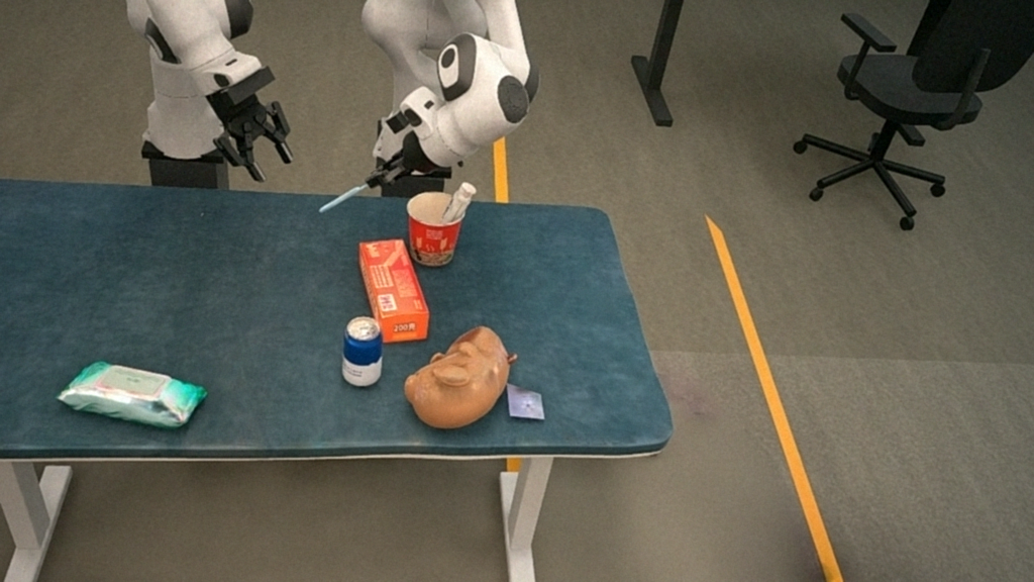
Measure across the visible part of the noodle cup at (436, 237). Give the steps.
Real size ≈ 14.8 cm
Endpoints: (436, 191), (436, 265)
Size in pixels = 265 - 191 = 74 px
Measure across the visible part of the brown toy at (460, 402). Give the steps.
Real size ≈ 16.7 cm
Endpoints: (426, 423), (508, 373)
Size in pixels = sqrt((508 - 426)^2 + (423 - 373)^2) = 96 px
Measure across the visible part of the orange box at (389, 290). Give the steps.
Real size ≈ 9.6 cm
Endpoints: (368, 297), (417, 283)
Size in pixels = sqrt((417 - 368)^2 + (297 - 283)^2) = 51 px
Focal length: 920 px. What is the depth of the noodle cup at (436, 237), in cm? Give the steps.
Depth = focal length * real size / size in pixels = 920 * 14.8 / 74 = 184.0 cm
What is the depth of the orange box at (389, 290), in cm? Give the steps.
Depth = focal length * real size / size in pixels = 920 * 9.6 / 51 = 173.2 cm
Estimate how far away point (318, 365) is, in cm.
160.5
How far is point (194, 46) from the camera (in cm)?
147.7
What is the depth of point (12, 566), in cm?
203.5
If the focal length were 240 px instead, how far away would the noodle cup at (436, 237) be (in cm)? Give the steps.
Depth = focal length * real size / size in pixels = 240 * 14.8 / 74 = 48.0 cm
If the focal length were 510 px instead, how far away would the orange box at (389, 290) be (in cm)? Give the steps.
Depth = focal length * real size / size in pixels = 510 * 9.6 / 51 = 96.0 cm
